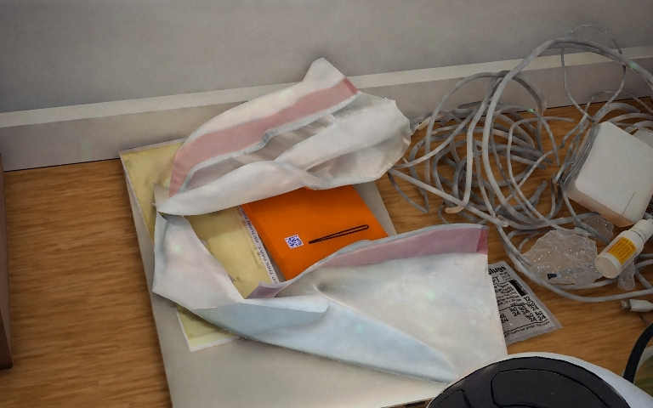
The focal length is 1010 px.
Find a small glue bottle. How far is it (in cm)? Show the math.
Pixel: (628, 245)
Edges: (611, 243), (630, 262)
Size in pixels = √((630 - 611)² + (262 - 243)²) = 27 px
Physical size ≈ 2.3 cm
Distance from the camera = focal length · physical size / size in pixels = 1010 · 2.3 / 27 = 86.0 cm
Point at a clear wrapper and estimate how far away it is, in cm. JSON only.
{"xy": [558, 267], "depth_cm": 85.9}
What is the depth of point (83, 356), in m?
0.776
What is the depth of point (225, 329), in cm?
77.5
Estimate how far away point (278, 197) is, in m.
0.865
